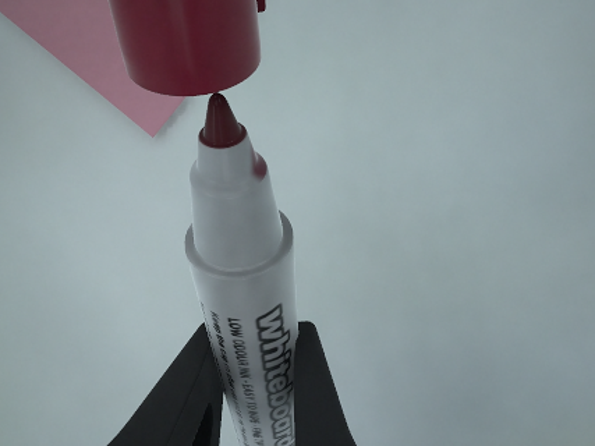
Not the pixel distance, the real one: how far is the surface at 266,180 from the surface at 264,420 in inches? No need to be exact. Format: JSON
Answer:
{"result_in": 2}
What's the camera depth reading for the white marker at 241,219 in inches? No need to be exact. Format: JSON
Answer:
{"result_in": 3}
how much behind the surface at 344,439 is the surface at 148,94
Answer in inches. No need to be exact. Format: JSON
Answer:
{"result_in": 6}
